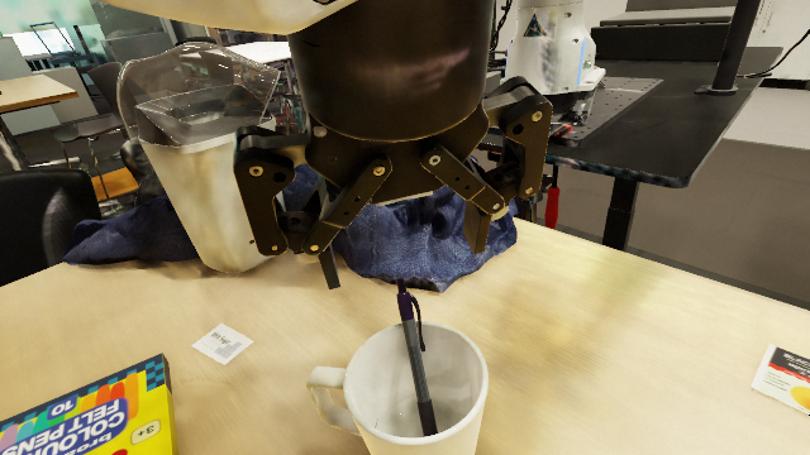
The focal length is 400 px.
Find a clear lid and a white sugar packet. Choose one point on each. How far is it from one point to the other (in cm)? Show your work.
Clear lid: at (199, 103), depth ≈ 43.1 cm
White sugar packet: at (228, 346), depth ≈ 41.7 cm
Gap across the image ≈ 26.5 cm
Depth gap = 43.1 - 41.7 = 1.4 cm
Straight-line distance = √(gap across the image² + depth gap²) = √(26.5² + 1.4²) = 26.5 cm
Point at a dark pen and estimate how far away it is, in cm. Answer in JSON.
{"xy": [415, 360], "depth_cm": 28.6}
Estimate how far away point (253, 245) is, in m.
0.53
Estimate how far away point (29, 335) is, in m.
0.47
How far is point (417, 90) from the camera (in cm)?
12.6
